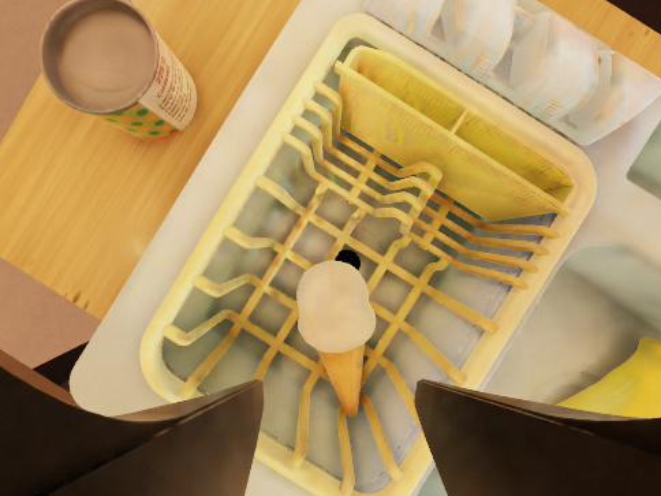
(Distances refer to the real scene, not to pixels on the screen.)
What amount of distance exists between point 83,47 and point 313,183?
5.85 inches

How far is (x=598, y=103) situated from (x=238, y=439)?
0.571 ft

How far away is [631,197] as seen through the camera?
0.459 feet

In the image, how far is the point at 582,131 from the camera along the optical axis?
0.431ft

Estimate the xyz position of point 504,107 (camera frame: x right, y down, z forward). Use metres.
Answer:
(0.072, -0.060, 0.127)

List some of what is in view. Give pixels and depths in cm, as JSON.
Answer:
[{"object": "toy ice cream cone", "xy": [324, 295], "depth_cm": 14.4}, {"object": "yellow dish rack", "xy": [525, 153], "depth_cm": 13.3}, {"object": "can", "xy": [120, 43], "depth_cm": 15.5}]

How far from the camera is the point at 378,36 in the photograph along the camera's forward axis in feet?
0.40

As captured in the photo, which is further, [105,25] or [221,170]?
[105,25]

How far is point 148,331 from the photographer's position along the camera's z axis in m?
0.13

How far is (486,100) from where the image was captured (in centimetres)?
12.7

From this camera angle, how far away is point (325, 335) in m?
0.15

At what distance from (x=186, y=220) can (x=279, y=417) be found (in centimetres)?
10.7

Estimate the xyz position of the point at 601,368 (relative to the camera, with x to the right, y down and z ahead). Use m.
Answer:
(0.170, 0.073, 0.208)

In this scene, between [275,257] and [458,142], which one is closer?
[458,142]

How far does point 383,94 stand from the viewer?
0.12 meters

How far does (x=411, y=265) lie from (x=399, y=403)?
0.08m

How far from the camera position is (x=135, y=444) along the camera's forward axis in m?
0.04

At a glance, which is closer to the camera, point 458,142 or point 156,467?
point 156,467
